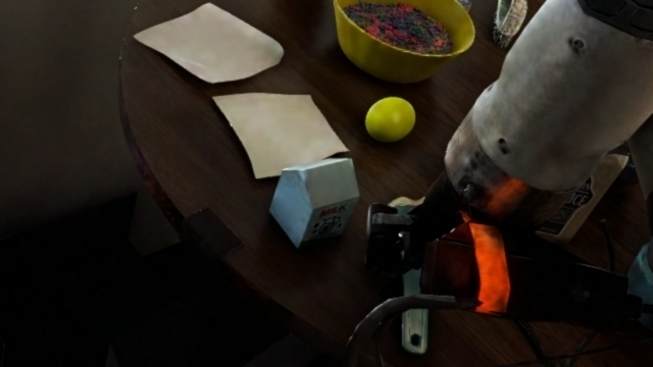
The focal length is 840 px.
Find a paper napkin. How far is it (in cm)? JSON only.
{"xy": [274, 144], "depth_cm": 82.8}
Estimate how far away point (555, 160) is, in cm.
50.6
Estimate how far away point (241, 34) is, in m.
0.942
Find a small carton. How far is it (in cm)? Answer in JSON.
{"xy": [316, 208], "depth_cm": 71.4}
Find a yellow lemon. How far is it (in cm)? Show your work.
Pixel: (380, 125)
Opposite edges: (366, 119), (415, 119)
Apparent size = 415 - 366 = 49 px
True size ≈ 5.2 cm
Distance = focal length × true size / apparent size = 840 × 5.2 / 49 = 89.1 cm
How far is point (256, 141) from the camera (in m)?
0.823
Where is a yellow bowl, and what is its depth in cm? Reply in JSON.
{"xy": [367, 53], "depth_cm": 93.9}
